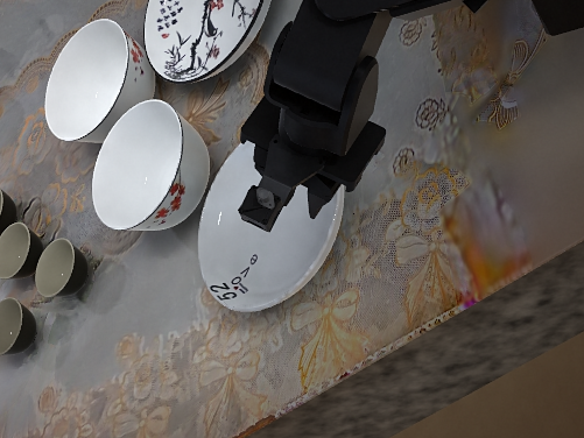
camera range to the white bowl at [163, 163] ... 1.9 meters
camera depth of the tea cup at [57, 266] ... 1.9 meters
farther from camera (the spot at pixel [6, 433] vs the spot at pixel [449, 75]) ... The spot at pixel [6, 433]
